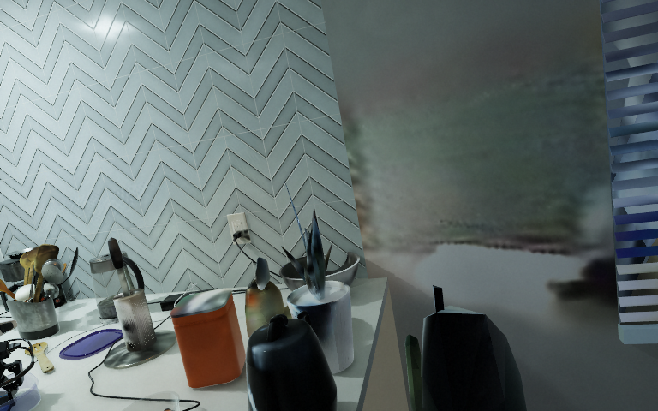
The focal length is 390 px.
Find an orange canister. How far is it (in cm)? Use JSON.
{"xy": [194, 329], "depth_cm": 87.9}
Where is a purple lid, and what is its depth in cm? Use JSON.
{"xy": [84, 348], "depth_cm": 123.2}
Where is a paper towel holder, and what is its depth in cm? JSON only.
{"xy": [128, 360], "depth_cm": 107.9}
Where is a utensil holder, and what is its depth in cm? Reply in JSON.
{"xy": [32, 323], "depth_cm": 136.9}
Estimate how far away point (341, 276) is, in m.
1.213
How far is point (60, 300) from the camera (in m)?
1.721
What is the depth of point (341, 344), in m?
0.861
